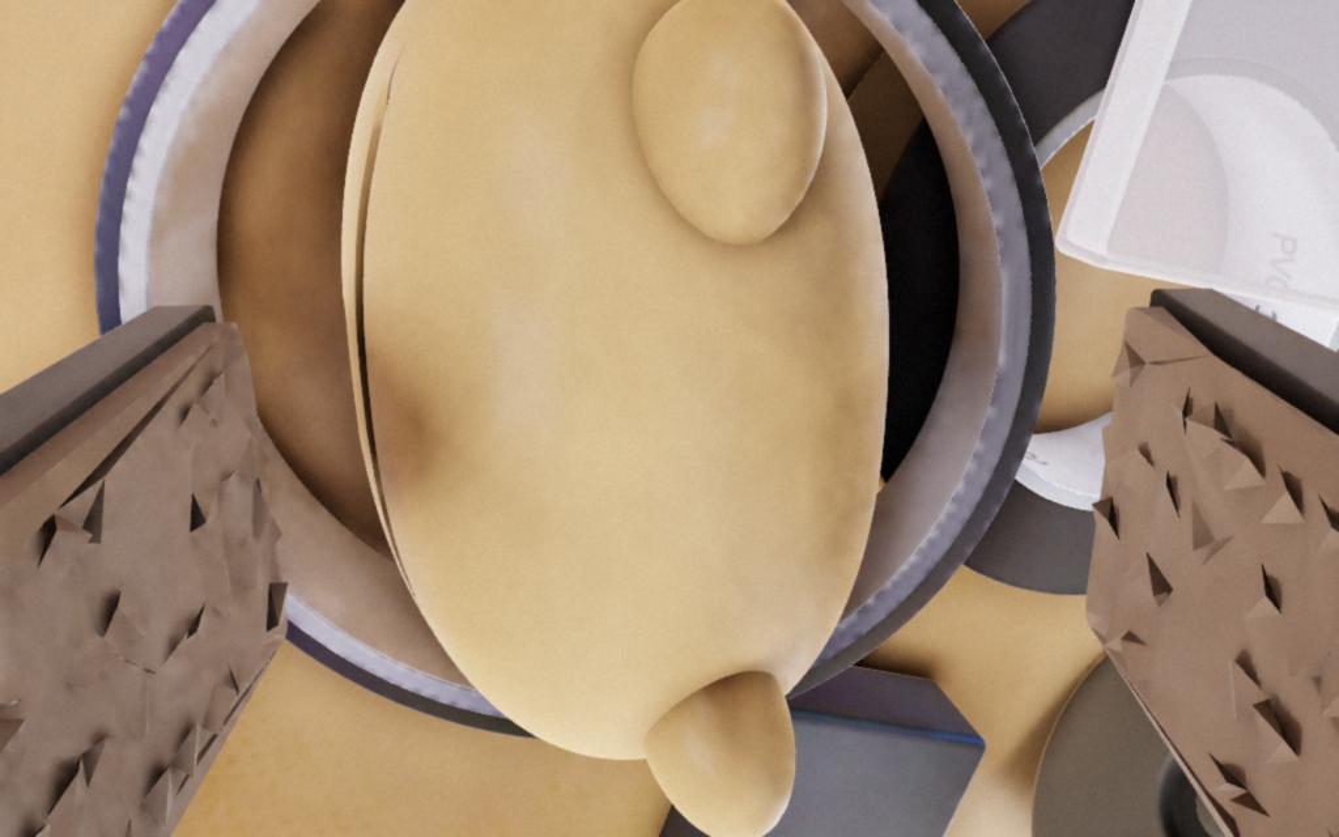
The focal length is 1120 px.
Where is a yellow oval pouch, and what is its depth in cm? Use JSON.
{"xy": [559, 381], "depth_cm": 6.8}
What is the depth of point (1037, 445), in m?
0.135
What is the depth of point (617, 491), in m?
0.069
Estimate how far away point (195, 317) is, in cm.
7.4
